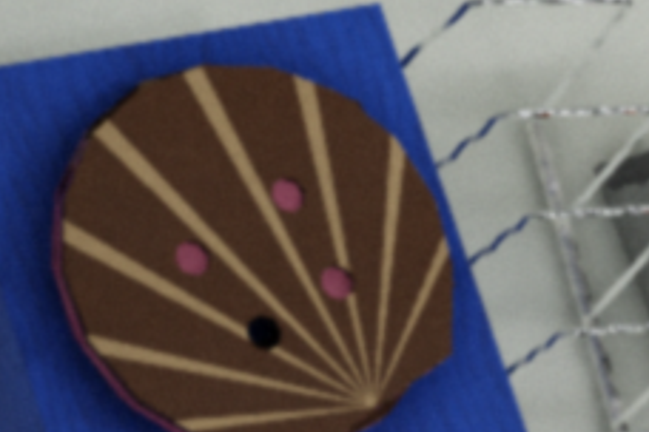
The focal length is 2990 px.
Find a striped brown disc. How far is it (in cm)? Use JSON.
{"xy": [357, 351], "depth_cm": 83.2}
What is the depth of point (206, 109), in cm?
83.3
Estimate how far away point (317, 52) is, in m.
0.870
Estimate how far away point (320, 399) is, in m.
0.823
